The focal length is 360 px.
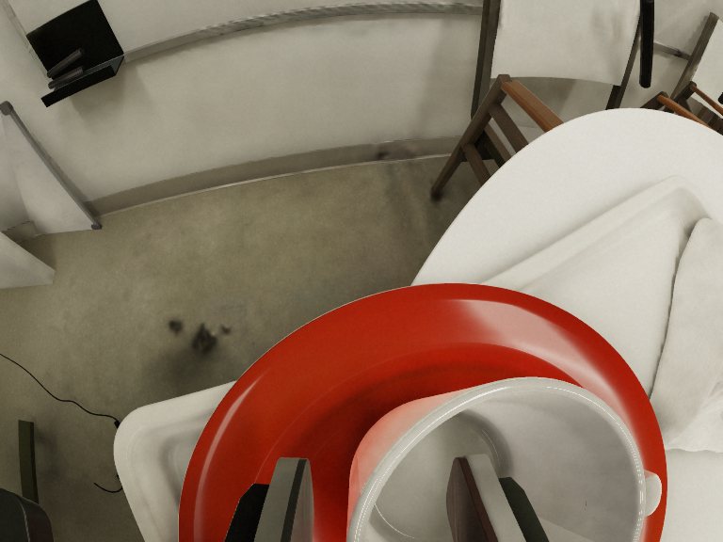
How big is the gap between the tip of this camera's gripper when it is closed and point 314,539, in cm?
10.5

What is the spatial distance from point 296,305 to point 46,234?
3.543ft

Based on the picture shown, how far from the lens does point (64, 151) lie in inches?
29.83

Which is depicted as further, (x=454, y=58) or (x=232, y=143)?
(x=232, y=143)

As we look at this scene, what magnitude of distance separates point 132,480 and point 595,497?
0.636ft

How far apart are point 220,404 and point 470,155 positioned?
29.40 inches

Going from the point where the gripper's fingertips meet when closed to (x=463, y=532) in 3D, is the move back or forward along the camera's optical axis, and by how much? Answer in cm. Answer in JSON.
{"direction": "back", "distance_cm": 1.8}

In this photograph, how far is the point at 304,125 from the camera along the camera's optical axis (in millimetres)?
940

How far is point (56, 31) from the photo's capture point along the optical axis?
0.445 meters

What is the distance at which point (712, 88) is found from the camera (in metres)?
0.671

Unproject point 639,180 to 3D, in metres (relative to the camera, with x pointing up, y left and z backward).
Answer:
(0.079, -0.242, -0.243)

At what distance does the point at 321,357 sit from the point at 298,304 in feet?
2.631

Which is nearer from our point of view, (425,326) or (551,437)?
(551,437)

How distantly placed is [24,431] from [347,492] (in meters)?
1.237

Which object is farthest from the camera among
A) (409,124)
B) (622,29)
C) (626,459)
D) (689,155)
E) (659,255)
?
(409,124)

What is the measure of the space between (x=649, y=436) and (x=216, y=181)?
1.175 meters

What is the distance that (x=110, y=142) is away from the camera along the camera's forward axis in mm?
799

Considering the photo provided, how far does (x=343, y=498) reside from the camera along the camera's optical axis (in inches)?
5.87

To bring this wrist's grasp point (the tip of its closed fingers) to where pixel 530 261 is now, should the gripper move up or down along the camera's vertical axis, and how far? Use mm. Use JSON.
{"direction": "up", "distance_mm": 56}

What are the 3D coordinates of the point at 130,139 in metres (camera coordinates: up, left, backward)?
(0.363, 0.639, -0.816)

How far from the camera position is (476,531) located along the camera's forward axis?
53mm

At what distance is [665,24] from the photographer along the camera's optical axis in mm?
624

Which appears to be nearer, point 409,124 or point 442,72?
point 442,72

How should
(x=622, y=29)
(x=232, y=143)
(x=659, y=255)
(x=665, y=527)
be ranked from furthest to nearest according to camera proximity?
(x=232, y=143), (x=622, y=29), (x=659, y=255), (x=665, y=527)

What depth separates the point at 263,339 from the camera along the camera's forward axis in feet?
2.971

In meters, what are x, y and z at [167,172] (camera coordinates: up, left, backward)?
(0.302, 0.597, -0.977)

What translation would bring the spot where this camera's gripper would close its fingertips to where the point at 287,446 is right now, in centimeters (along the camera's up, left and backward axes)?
(-2.8, 3.8, -7.1)
